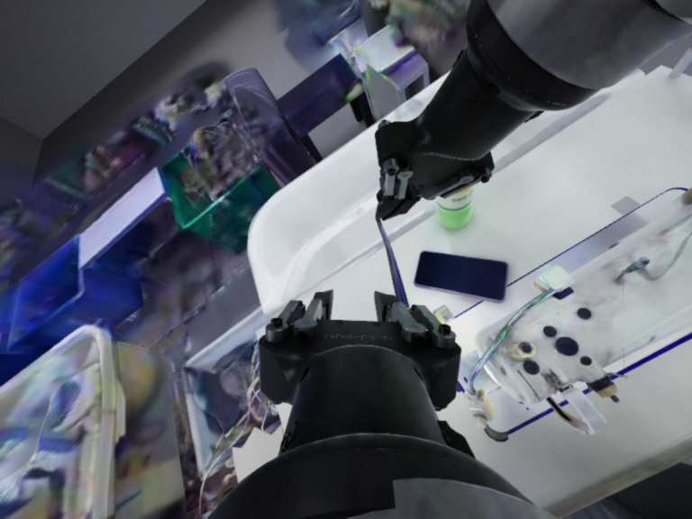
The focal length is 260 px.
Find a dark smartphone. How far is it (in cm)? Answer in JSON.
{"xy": [450, 279], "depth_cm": 51.2}
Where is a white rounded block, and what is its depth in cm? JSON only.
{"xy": [547, 287], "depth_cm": 26.6}
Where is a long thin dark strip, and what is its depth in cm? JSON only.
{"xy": [401, 289], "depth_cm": 25.2}
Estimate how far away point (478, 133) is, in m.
0.140
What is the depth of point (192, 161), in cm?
154.5
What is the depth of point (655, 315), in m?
0.232
